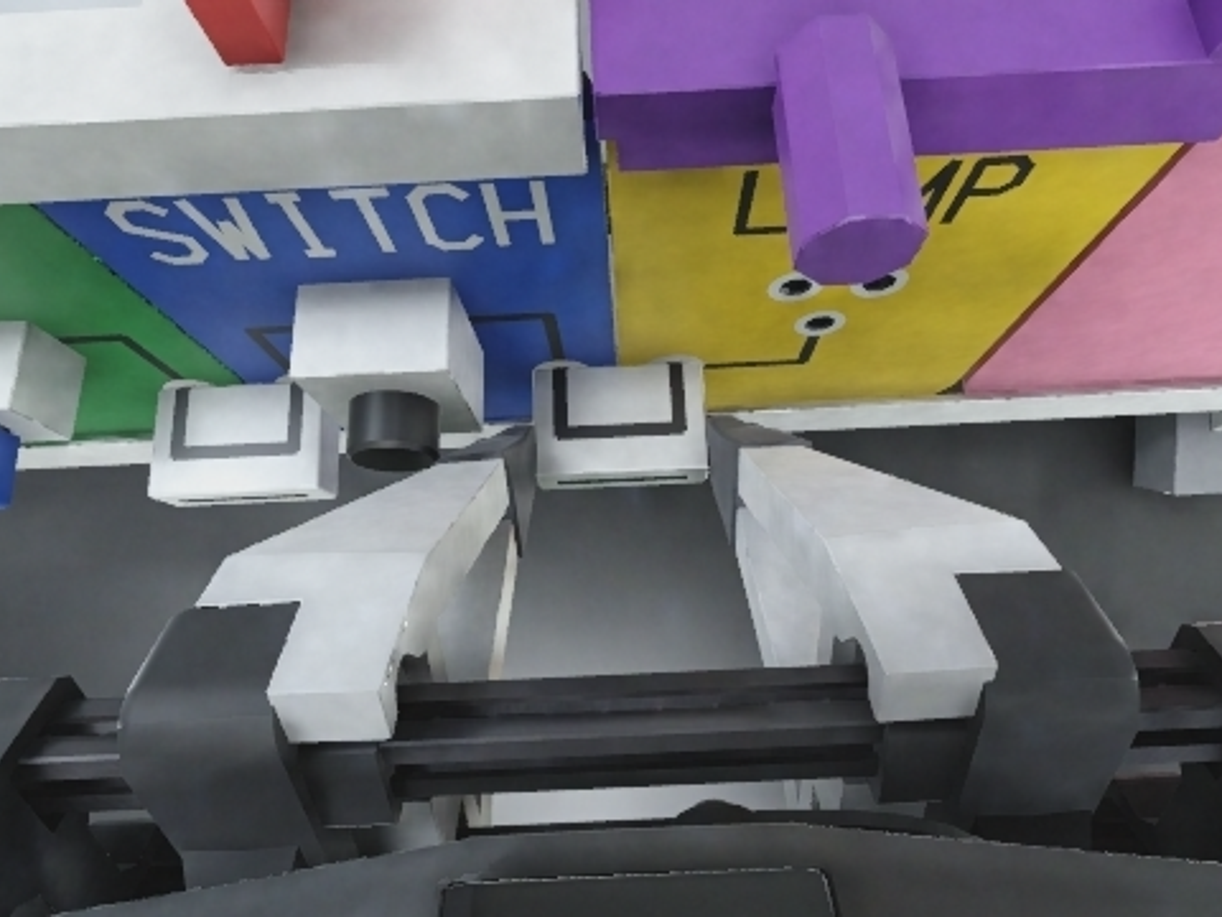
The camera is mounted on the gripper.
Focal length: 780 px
<question>Check the length of the link at (642, 406). Tell me briefly.</question>
<answer>The overall length of the link at (642, 406) works out to 3.6 centimetres.</answer>
<question>open gripper how much for the link at (642, 406)? Tell me briefly.</question>
<answer>The true width of the link at (642, 406) is 2.5 centimetres.</answer>
